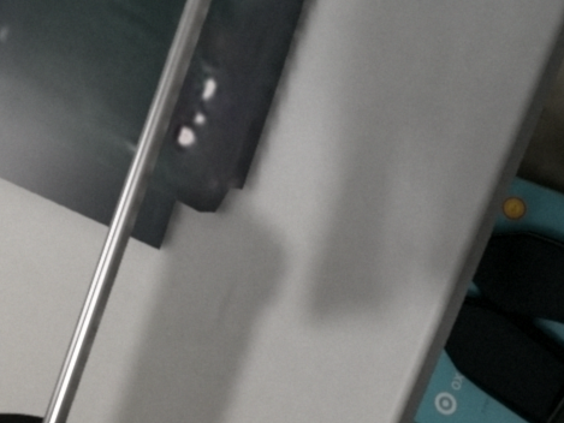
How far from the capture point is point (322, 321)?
0.834 feet

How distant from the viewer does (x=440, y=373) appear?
37.55 inches

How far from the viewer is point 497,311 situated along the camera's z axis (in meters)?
0.886

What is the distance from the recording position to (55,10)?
0.953 feet

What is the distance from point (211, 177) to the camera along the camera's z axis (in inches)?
10.46

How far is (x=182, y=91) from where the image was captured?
0.269m

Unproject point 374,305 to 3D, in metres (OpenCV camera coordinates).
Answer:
(0.027, 0.027, 0.247)

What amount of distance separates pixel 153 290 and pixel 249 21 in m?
0.095

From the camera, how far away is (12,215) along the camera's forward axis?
305mm

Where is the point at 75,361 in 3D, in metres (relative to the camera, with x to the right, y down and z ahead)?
(-0.042, 0.030, 0.170)

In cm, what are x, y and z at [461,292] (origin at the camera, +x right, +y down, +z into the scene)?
(5.4, 2.4, 25.4)

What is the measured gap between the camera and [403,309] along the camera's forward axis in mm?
244

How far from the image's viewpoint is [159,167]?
0.898 feet
